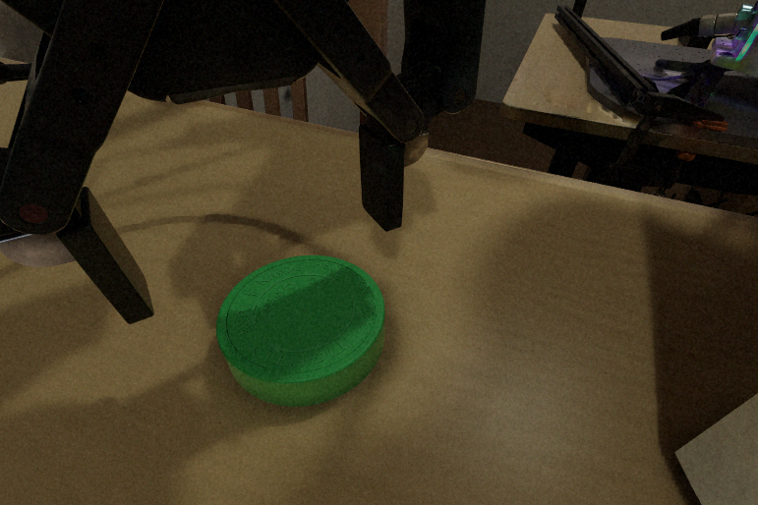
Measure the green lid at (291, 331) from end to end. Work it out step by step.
Real span: about 6.7 cm
Endpoints: (216, 331), (384, 331)
Span in pixels = 384 - 216 = 168 px
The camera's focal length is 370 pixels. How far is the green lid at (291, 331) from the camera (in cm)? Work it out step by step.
Depth = focal length * real span / span in pixels = 370 * 6.7 / 168 = 14.8 cm
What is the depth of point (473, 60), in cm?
11.6
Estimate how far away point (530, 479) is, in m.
0.130
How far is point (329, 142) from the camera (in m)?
0.309
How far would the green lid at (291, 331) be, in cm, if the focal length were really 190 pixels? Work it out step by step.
Depth = focal length * real span / span in pixels = 190 * 6.7 / 168 = 7.6 cm
